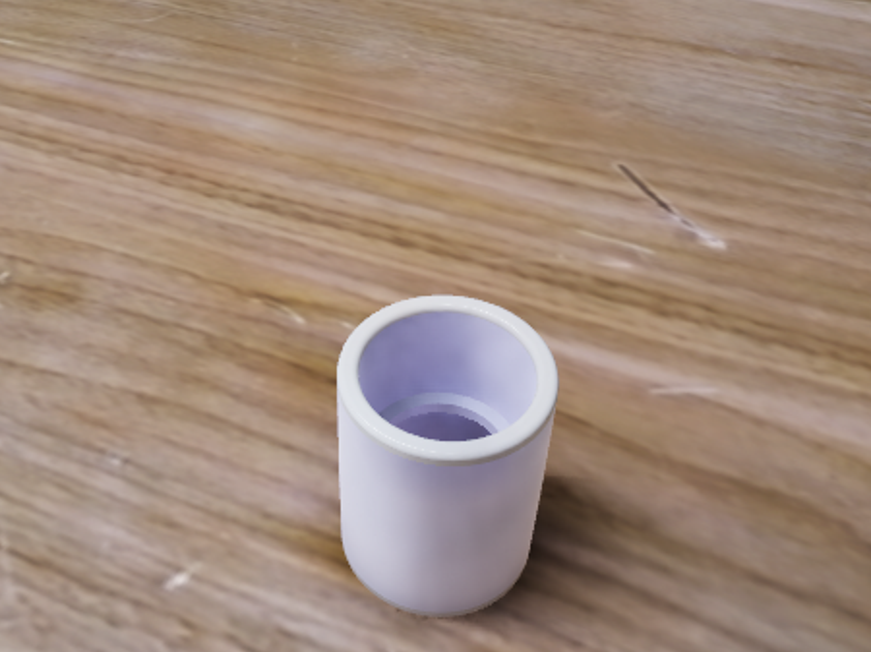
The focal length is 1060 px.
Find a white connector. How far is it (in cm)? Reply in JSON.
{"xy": [451, 384], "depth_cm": 18.3}
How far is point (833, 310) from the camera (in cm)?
23.2
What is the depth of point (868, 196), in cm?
26.2
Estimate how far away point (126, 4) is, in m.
0.336
